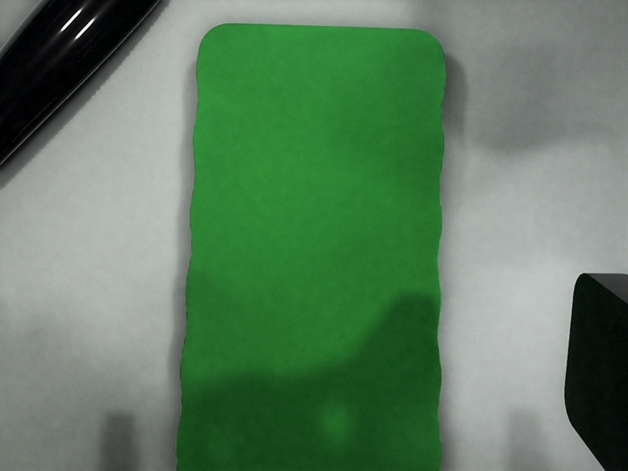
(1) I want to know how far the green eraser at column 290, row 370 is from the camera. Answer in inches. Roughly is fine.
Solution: approx. 6 inches
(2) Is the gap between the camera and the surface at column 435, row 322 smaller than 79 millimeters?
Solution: no
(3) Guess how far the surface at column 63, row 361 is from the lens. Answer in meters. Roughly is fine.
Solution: approx. 0.16 meters
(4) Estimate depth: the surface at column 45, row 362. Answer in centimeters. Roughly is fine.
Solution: approx. 16 centimeters
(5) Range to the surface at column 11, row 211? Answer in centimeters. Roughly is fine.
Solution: approx. 17 centimeters
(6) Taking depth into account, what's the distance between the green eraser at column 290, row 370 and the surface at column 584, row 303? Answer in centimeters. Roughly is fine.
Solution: approx. 7 centimeters
